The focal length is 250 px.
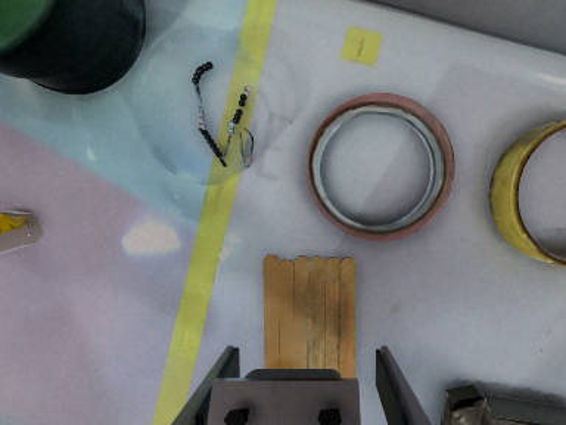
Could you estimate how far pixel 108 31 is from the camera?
0.14 metres

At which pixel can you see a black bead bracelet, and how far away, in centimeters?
[196, 73], 15.5 centimeters

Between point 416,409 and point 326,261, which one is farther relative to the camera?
point 326,261

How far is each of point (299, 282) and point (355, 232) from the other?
0.158 ft

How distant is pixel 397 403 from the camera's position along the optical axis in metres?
0.09

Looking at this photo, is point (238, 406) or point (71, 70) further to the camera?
point (71, 70)

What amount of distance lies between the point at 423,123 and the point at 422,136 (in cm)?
1.2

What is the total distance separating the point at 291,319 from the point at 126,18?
0.640ft

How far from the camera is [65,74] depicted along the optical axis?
0.495ft

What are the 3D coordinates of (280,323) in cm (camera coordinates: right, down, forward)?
(0.1, 7.0, 15.9)

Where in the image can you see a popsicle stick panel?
(310,292)

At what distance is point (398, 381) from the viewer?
102 mm

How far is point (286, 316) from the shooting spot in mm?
158

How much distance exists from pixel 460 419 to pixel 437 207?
0.428ft

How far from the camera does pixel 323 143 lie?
13.7cm

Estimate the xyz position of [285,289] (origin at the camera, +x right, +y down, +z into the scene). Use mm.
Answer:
(4, 48, 157)

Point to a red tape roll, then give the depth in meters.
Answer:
[378,104], 0.131 meters

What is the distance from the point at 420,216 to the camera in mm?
131

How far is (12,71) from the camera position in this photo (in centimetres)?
14.0

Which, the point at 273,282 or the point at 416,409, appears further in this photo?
the point at 273,282
